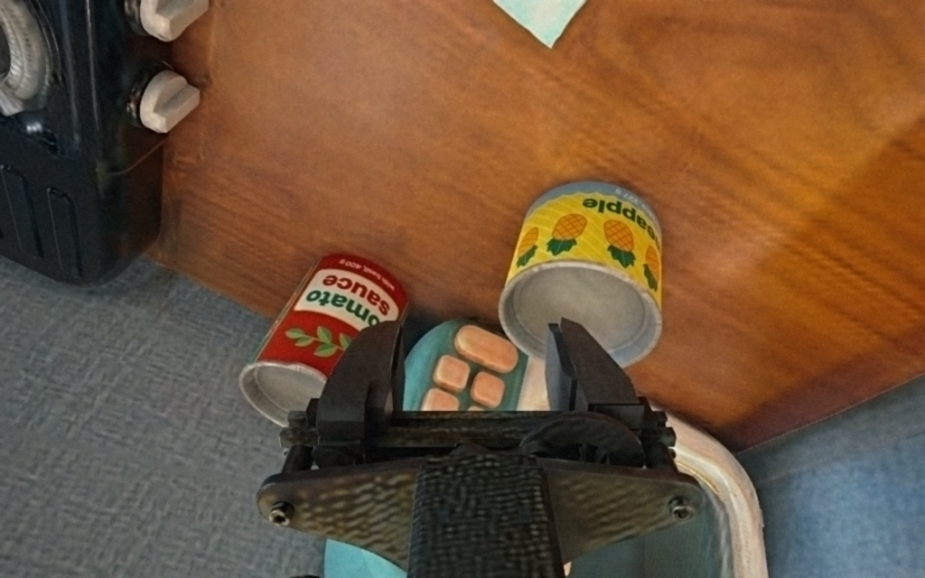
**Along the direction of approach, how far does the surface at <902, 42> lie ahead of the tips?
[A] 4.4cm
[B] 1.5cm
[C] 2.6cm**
A

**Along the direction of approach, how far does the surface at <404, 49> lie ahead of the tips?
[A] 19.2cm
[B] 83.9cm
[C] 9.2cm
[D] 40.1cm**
C

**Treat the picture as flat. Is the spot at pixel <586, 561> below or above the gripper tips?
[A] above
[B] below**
B

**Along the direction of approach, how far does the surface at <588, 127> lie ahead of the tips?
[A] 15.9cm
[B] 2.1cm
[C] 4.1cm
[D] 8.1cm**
D

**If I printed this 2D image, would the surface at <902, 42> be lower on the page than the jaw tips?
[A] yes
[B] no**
B

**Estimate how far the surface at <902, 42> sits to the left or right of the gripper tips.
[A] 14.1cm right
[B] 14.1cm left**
A

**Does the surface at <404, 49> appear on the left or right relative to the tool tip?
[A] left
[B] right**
A

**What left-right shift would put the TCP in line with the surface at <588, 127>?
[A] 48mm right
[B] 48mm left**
A

